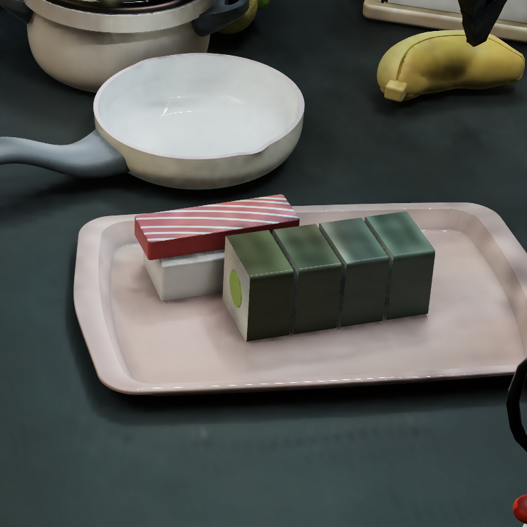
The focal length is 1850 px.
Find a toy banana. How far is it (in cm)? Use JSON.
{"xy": [456, 69], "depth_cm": 107.6}
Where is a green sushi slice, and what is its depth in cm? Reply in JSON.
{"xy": [267, 283], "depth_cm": 85.5}
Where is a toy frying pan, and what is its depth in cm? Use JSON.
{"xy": [190, 98], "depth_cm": 105.5}
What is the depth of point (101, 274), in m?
0.900
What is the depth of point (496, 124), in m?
1.067
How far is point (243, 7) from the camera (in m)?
1.074
